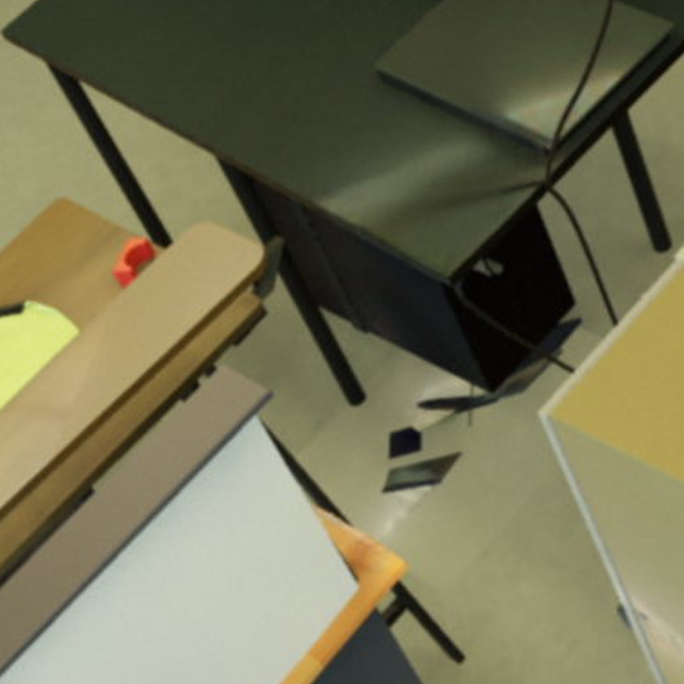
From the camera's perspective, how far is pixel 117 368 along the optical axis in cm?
233.5

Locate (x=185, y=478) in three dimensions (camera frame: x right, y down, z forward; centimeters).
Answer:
(-15.6, 13.6, 202.1)

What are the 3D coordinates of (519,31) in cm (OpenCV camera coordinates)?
(24.5, -42.7, 278.4)

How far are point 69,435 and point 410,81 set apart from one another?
2.617ft

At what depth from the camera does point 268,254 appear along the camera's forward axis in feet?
7.87

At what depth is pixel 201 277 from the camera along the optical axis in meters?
2.39

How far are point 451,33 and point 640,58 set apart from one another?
0.30m

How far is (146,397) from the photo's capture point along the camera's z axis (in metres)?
2.48

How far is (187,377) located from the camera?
2.48 metres

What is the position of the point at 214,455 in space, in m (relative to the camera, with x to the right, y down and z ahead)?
(-0.128, 0.114, 2.037)

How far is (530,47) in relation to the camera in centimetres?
275.3

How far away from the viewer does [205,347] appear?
2500 mm

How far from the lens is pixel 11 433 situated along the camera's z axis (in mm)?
2325

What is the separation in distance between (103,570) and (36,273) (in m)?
0.81

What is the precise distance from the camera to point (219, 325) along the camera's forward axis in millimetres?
2517

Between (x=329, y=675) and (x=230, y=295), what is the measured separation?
45.5 centimetres
